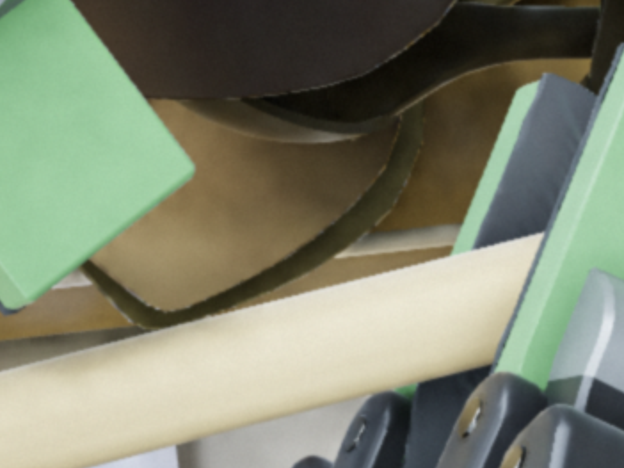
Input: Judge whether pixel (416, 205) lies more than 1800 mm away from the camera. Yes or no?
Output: No.
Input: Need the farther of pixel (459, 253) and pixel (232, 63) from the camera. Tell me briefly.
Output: Of pixel (459, 253) and pixel (232, 63), the more remote from the camera is pixel (232, 63).
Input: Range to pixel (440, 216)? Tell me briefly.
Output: The camera is separated from pixel (440, 216) by 1166 mm.
